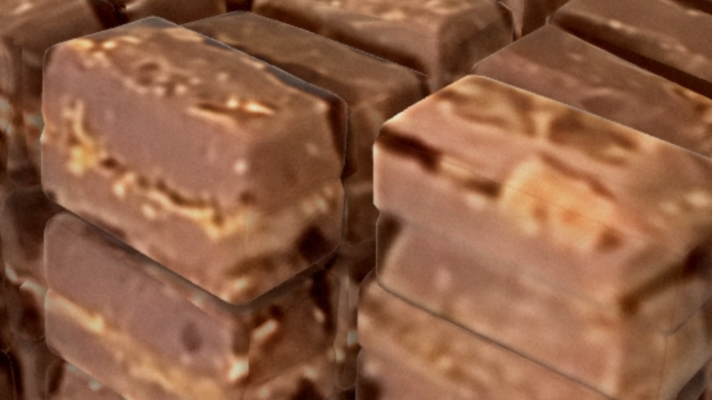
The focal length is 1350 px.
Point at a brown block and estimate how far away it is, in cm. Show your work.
Pixel: (268, 169)
Endpoints: (42, 88), (341, 225)
Apparent size = √((341 - 42)² + (225 - 88)²) = 329 px
Actual size ≈ 5.9 cm
Depth = focal length × actual size / apparent size = 1350 × 5.9 / 329 = 24.2 cm
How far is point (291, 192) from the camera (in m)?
0.232
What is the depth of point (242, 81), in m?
0.237
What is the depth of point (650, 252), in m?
0.208
